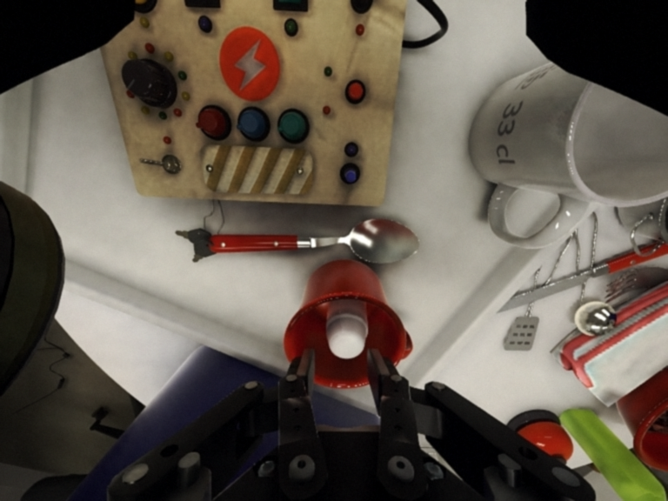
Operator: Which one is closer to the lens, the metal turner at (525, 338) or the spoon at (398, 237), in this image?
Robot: the spoon
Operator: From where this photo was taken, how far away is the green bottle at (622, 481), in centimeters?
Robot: 25.5 cm
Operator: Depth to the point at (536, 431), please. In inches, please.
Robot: 12.0 in
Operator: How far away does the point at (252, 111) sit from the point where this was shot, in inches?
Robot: 6.3 in
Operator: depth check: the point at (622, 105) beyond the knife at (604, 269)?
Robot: no
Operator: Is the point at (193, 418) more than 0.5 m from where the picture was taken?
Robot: no
